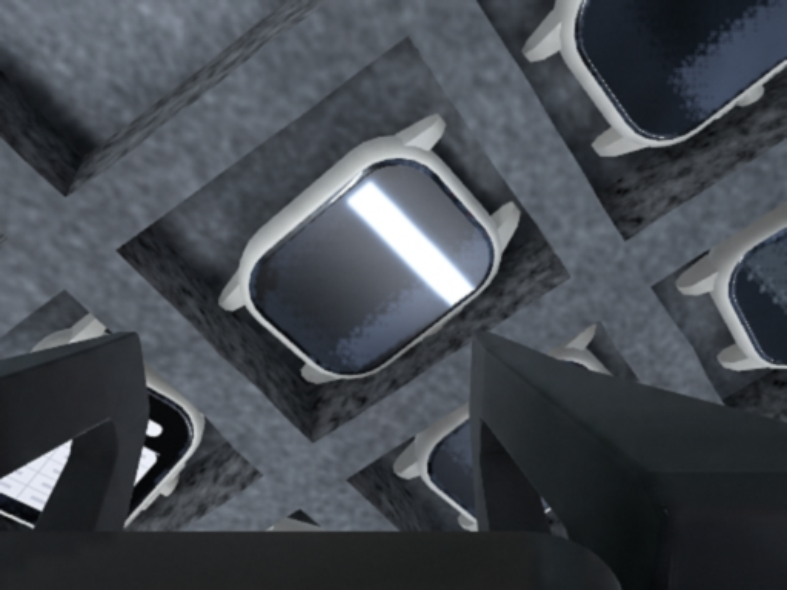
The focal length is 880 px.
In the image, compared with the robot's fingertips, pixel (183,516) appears lower.
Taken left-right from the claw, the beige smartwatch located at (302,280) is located 0.5 cm to the left.
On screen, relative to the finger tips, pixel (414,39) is higher.
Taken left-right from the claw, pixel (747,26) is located 7.5 cm to the right.
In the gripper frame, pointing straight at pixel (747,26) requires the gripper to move up.
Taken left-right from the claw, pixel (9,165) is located 4.9 cm to the left.
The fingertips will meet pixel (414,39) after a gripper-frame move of 1.6 cm to the right, 4.1 cm up and 3.5 cm forward.
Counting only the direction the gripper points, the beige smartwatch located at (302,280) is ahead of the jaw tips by 4.3 cm.
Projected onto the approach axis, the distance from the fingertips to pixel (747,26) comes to 5.1 cm.
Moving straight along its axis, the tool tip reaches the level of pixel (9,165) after 2.7 cm.
